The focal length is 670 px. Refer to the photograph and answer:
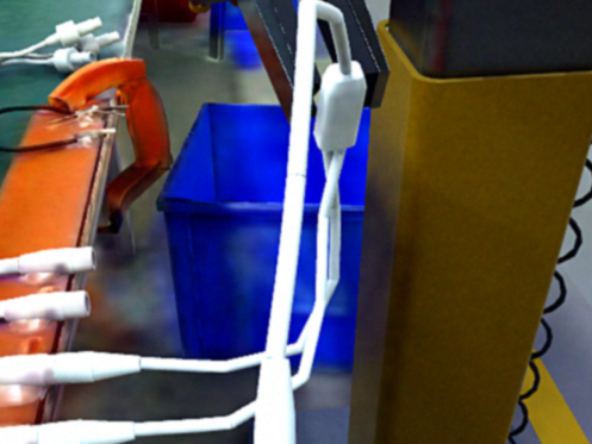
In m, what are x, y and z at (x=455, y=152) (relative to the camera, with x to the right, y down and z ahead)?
(0.131, -0.056, 0.562)

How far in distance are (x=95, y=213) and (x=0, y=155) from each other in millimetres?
106

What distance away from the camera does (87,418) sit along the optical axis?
1.194 metres

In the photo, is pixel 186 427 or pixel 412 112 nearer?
pixel 186 427

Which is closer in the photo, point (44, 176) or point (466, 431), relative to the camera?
point (44, 176)

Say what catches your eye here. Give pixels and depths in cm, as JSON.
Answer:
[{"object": "white cable connector", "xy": [64, 433], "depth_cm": 23.5}, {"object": "white splitter cable", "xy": [66, 58], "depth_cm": 54.9}, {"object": "orange clamp", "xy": [144, 119], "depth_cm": 54.2}]

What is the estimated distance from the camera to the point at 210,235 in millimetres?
1138

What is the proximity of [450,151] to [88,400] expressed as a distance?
0.929 meters

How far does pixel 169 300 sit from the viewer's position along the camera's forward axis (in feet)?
4.819

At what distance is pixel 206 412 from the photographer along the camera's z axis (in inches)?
47.59

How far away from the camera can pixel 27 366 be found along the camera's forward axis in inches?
10.30

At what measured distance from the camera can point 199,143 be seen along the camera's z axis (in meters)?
1.353

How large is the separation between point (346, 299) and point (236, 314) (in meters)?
0.206

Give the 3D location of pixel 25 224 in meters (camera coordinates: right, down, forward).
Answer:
(-0.150, 0.001, 0.366)

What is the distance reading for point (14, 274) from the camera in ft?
1.078

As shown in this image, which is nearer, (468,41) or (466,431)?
(468,41)

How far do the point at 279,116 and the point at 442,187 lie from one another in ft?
2.875

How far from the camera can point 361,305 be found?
807 mm
